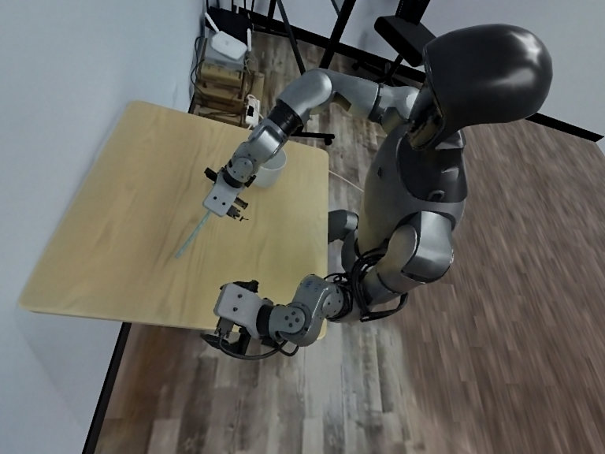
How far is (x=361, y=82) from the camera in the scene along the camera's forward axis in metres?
0.50

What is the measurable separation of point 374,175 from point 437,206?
0.444 ft

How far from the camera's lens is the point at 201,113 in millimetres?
1640

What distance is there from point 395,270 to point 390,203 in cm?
11.0

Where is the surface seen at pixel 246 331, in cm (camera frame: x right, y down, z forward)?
(-8.9, 16.6, 43.1)

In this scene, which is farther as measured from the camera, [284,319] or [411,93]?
[411,93]

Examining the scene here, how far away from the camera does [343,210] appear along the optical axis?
0.86 meters

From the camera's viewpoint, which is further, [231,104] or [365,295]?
[231,104]

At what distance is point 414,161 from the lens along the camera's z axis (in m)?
0.43

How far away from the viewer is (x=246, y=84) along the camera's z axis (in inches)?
73.50

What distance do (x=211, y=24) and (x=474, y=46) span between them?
1.74m

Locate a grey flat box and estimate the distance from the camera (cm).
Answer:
(215, 61), 151.3 cm

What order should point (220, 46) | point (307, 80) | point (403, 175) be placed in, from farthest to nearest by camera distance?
point (220, 46), point (307, 80), point (403, 175)

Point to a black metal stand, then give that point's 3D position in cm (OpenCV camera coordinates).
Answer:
(344, 15), at (19.0, -95.2, 122.1)

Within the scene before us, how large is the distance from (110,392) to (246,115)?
1534 millimetres

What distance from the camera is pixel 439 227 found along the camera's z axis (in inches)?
15.72

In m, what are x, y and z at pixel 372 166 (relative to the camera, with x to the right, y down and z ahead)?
(0.136, -0.118, 0.529)

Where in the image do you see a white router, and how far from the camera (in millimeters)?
[229, 48], 1530 millimeters

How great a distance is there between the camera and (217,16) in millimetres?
1601

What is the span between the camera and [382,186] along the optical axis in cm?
46.9
